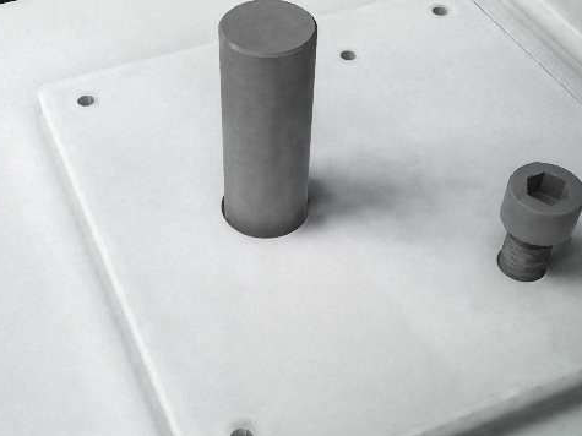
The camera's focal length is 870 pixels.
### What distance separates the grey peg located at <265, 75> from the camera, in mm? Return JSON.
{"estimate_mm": 139}

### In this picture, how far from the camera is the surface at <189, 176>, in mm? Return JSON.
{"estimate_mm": 176}

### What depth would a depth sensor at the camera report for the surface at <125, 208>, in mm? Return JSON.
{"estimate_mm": 170}

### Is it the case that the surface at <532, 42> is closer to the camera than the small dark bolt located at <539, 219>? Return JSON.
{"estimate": false}

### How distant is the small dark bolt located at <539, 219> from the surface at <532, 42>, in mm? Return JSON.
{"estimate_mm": 93}

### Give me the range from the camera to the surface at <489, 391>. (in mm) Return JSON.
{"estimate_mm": 144}

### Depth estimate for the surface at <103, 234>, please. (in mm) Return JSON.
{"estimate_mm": 165}

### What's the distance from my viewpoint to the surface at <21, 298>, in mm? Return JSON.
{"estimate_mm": 164}

